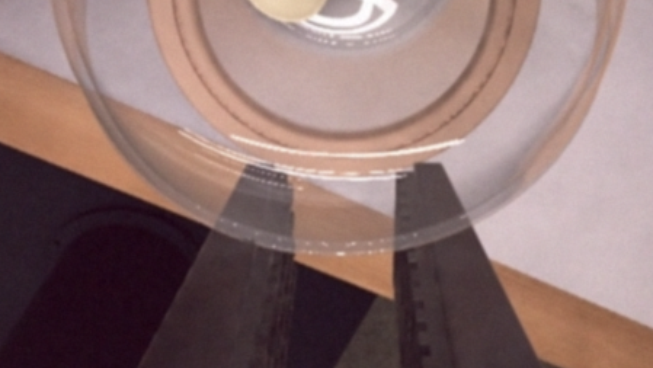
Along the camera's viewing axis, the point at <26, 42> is 10 in out.
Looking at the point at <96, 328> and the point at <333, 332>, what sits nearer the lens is the point at <96, 328>.
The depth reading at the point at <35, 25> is 9 in.
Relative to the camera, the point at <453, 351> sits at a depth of 3 in.
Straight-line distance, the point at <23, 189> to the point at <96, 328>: 9 in.
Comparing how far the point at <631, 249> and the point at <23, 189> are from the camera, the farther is the point at <23, 189>.
